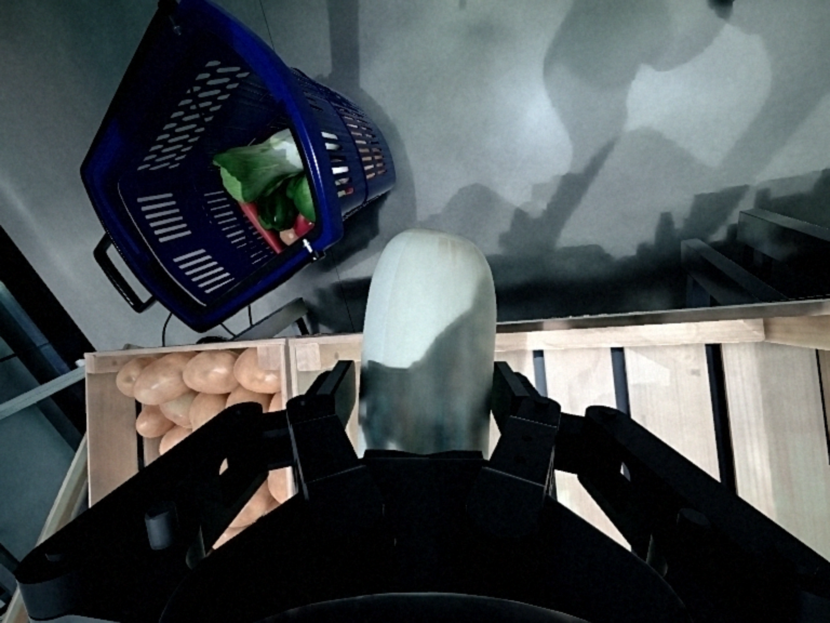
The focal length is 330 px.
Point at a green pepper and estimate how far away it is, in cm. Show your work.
Pixel: (277, 217)
Endpoints: (276, 190), (276, 230)
Apparent size = 230 − 190 = 40 px
True size ≈ 8.7 cm
Depth = focal length × true size ÷ apparent size = 330 × 8.7 ÷ 40 = 71.8 cm
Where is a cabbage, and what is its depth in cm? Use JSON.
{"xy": [442, 336], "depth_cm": 11.0}
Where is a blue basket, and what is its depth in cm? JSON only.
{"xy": [169, 49], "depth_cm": 40.2}
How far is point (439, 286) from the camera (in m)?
0.109
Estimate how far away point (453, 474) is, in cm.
7.7
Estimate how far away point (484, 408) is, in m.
0.127
